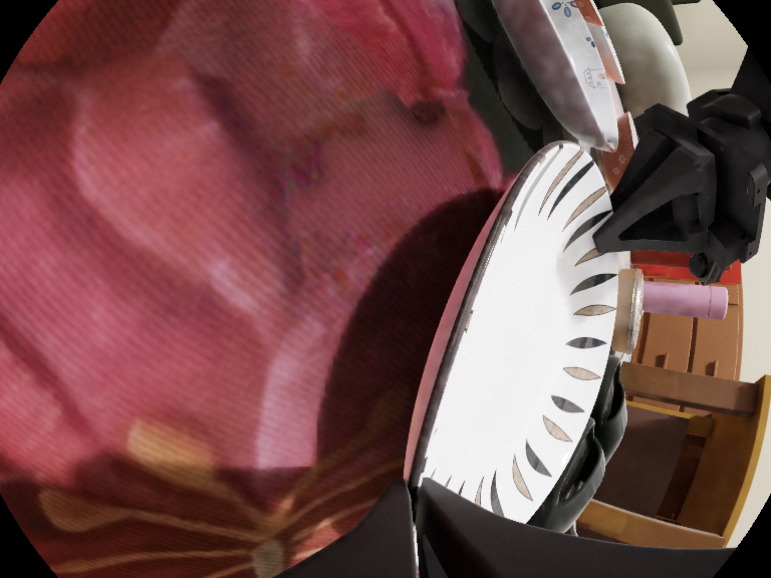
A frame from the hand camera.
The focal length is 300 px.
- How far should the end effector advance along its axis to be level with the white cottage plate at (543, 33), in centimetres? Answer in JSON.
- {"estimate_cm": 2.2}
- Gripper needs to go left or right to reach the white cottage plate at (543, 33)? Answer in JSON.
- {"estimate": "right"}
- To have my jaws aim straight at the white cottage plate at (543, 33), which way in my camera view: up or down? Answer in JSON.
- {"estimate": "up"}
